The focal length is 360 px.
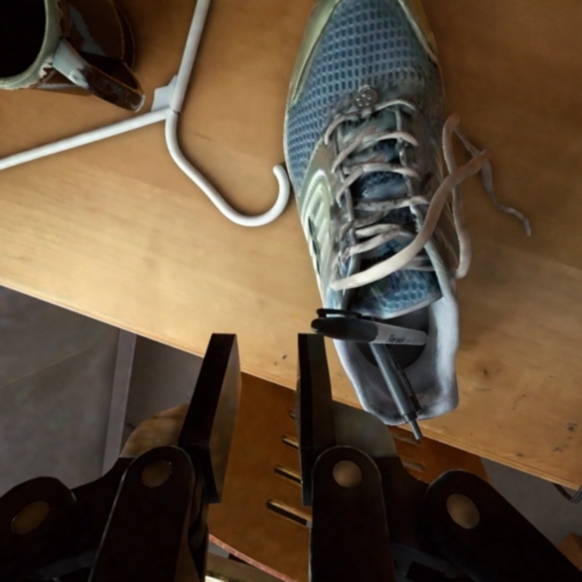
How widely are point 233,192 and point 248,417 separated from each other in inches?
11.26

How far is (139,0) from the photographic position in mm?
245

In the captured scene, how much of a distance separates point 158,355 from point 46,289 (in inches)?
38.27

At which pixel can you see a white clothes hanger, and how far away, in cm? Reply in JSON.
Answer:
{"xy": [170, 95], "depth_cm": 25.8}

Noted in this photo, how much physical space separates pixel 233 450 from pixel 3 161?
1.152 ft

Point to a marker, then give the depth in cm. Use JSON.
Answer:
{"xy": [408, 335], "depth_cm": 23.1}

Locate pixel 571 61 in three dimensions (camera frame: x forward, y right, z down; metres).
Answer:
(0.221, 0.172, -0.140)

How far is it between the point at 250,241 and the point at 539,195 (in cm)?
21.1

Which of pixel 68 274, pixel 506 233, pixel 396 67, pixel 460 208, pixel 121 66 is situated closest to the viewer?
pixel 460 208

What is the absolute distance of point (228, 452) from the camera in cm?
9.1

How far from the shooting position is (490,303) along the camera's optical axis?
28.1 cm

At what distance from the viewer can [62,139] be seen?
288 millimetres

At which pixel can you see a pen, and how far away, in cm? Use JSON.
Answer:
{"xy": [409, 405], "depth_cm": 20.6}

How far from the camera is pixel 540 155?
9.48 inches

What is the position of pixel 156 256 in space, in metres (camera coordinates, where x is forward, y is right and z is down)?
(0.312, -0.116, -0.030)

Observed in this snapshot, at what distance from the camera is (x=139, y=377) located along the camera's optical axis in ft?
4.29

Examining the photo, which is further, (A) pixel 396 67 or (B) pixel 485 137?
(B) pixel 485 137

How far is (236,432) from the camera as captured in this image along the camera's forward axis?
0.42 metres

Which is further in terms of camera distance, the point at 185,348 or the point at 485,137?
the point at 185,348

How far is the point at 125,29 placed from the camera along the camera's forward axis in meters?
0.24
